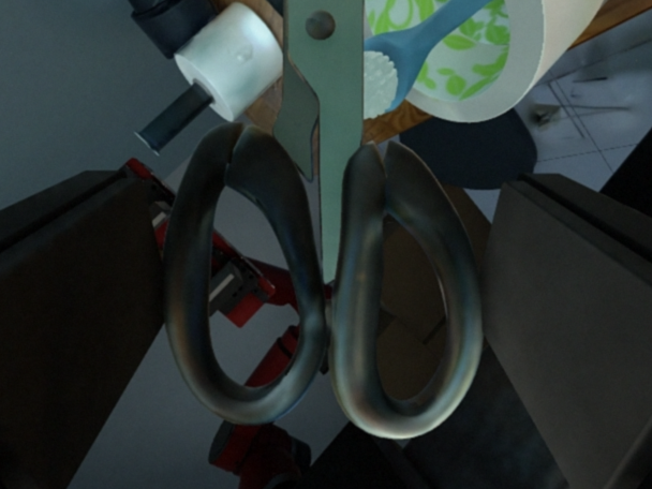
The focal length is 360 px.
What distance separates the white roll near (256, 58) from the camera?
46.0 cm.
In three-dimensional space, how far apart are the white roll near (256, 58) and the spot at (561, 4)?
40.3 cm.
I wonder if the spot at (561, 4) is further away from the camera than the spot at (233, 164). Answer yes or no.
Yes.
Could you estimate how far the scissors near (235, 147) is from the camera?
6.7 cm.
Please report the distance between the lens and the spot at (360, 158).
6.7 cm.
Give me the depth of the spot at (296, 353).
6.7 cm.
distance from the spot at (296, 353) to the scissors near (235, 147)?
4.0 cm.
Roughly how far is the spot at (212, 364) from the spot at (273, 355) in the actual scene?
58.3 cm.
